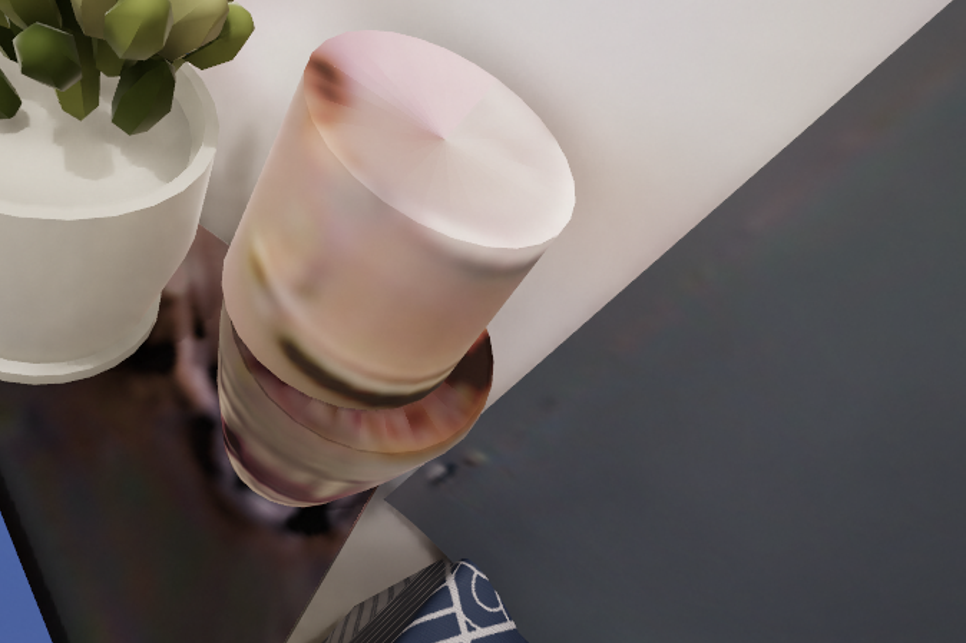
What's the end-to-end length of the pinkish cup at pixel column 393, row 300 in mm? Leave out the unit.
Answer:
72
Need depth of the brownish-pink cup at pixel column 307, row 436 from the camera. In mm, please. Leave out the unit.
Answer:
124
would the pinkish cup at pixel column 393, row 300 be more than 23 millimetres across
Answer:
yes
